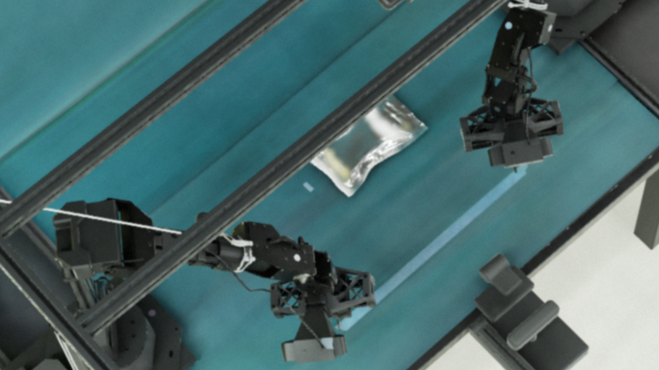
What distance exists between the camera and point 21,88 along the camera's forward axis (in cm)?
311.4

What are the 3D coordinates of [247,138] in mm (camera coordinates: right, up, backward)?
(-130, 75, -3179)

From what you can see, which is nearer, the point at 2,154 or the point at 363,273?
the point at 363,273

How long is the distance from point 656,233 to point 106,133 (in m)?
1.936

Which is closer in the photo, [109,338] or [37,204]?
[37,204]

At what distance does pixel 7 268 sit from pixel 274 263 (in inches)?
30.64

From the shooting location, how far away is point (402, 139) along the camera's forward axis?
3.157m

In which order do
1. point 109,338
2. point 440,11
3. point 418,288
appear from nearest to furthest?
point 109,338, point 418,288, point 440,11

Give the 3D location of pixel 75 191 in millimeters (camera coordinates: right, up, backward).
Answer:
(-402, -10, -3155)

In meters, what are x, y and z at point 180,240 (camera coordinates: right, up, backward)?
(-0.149, -0.056, -1.998)

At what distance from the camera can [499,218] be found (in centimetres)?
310.2

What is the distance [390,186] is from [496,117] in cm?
25.4

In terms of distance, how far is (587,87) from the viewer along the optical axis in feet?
10.465

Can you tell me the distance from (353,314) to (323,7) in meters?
0.542

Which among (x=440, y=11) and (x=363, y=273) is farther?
(x=440, y=11)

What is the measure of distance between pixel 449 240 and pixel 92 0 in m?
0.666

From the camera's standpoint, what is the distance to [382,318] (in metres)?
3.043

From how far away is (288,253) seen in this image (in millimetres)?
2754

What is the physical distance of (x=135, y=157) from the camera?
10.417 feet

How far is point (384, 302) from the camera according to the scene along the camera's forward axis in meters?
3.053

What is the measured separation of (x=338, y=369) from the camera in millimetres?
3011

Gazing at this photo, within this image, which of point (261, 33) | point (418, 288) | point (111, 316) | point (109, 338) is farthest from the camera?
point (418, 288)

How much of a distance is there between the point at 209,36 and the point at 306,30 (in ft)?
0.522
